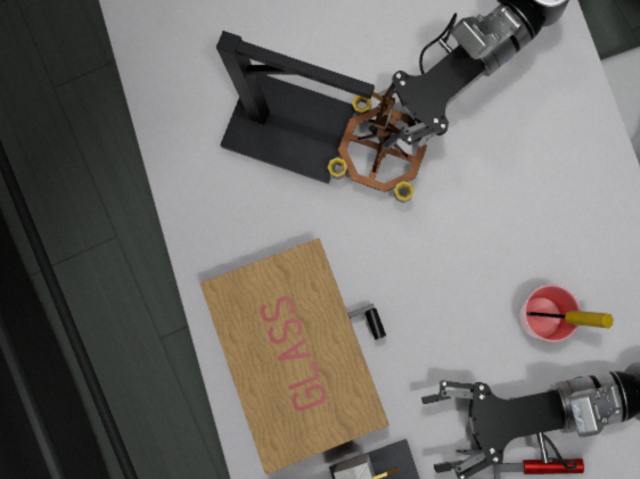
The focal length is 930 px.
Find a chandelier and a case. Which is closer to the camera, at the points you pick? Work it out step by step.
Chandelier: pixel (344, 163), depth ≈ 116.1 cm
Case: pixel (270, 361), depth ≈ 105.5 cm
Depths: 105.5 < 116.1
Answer: case
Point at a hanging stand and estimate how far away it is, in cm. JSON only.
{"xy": [296, 114], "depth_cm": 122.7}
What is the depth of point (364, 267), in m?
1.197
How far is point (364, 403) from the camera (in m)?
1.047
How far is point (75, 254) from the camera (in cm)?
192.9
